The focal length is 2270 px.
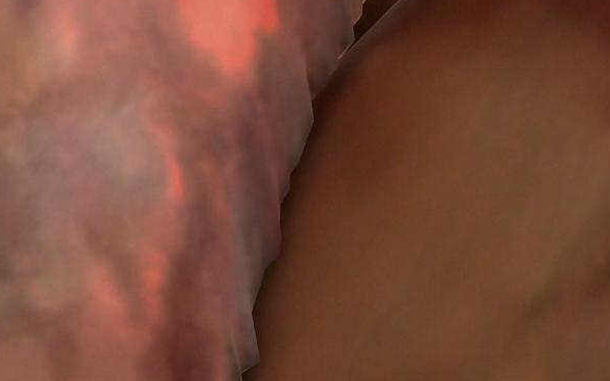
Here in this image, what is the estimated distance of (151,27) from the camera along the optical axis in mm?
270

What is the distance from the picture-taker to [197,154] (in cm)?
26.6

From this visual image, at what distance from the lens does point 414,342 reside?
10.78 inches

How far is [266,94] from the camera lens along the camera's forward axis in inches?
10.94

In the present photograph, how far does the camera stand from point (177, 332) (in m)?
0.26

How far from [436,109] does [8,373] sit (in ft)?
0.22

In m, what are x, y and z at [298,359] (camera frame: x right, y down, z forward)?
(-0.001, 0.021, 0.277)

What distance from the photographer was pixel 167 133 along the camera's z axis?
264mm

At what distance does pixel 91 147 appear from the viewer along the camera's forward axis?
0.856 feet

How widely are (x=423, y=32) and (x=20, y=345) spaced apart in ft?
0.24

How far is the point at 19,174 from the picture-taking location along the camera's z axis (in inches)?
10.30

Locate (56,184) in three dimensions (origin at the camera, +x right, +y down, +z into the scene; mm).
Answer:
(-29, -1, 261)

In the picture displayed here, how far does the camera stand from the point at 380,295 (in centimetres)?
27.7

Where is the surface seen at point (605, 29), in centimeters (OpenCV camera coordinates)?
(3.7, -2.0, 28.2)
